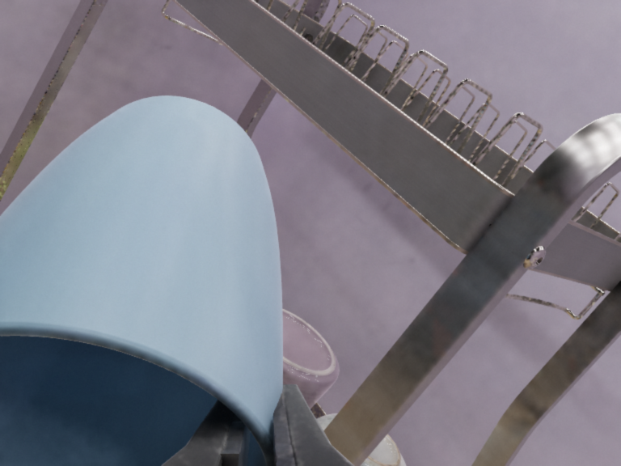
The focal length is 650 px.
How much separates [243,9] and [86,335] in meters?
0.295

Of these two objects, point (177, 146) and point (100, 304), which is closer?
point (100, 304)

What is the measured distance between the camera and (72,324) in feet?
0.331

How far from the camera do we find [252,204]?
0.158 meters

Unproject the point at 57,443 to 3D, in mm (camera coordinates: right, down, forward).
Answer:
(-63, 53, 162)

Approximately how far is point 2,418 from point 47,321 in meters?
0.071

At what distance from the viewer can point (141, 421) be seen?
0.173m

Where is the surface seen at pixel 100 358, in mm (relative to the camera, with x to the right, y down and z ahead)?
(-59, 35, 183)

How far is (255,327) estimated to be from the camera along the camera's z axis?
0.419 feet

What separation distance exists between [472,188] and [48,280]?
0.181 metres

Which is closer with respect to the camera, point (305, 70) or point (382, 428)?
point (382, 428)

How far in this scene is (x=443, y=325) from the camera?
0.256 metres

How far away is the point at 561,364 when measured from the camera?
41.4 centimetres

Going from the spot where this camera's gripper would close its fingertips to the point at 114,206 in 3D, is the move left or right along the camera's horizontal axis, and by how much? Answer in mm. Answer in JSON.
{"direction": "left", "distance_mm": 28}

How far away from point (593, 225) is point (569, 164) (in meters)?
0.246

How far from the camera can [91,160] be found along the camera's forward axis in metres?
0.145

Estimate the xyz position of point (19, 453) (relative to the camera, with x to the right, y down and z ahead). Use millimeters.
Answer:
(-69, 53, 155)

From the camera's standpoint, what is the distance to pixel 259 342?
0.415ft

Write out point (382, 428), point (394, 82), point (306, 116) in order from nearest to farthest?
point (382, 428), point (394, 82), point (306, 116)

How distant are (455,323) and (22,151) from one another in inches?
16.21

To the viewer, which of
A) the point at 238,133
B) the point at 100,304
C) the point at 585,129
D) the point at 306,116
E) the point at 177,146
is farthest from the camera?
the point at 306,116

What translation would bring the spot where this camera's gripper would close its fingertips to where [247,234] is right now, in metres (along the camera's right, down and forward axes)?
(-0.004, -0.030, 0.005)

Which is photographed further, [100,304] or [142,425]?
[142,425]

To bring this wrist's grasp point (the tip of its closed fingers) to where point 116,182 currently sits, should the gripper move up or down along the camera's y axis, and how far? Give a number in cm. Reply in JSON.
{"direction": "up", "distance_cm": 4.1}

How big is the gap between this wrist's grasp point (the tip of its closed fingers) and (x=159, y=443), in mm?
46

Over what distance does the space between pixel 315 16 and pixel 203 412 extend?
1.643ft

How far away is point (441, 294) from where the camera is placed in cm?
25.9
